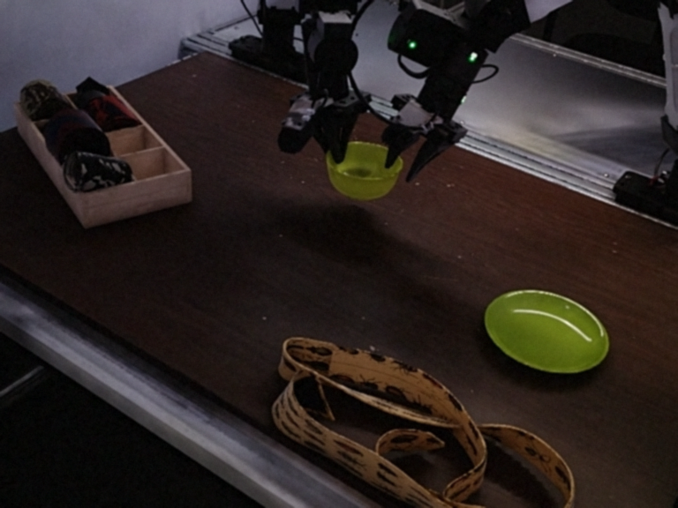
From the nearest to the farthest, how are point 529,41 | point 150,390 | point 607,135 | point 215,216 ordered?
point 150,390, point 215,216, point 607,135, point 529,41

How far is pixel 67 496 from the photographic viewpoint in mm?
1655

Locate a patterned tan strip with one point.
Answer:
(327, 359)

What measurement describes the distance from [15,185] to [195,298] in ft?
1.220

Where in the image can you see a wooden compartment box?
[150, 186]

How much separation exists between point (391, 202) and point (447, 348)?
0.326 metres

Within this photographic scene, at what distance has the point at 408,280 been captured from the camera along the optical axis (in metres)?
1.087

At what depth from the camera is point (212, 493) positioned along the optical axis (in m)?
1.693

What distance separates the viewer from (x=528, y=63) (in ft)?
5.677

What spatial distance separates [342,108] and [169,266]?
314 millimetres

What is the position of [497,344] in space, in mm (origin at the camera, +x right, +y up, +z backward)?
(189, -108, -968)

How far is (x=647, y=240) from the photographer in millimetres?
1218

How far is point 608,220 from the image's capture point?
1.255 m

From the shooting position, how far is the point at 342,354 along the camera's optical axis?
0.918 meters

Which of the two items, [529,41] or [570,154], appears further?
[529,41]

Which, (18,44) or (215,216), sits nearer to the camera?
(215,216)

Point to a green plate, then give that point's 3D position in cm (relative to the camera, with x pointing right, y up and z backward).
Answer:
(572, 332), at (29.3, -9.8, -102.2)

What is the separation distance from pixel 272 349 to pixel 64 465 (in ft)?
3.188

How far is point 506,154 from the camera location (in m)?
1.395

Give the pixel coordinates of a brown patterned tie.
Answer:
[48,95]

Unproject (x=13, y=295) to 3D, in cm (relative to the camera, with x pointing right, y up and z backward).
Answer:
(-40.8, -5.1, -102.0)
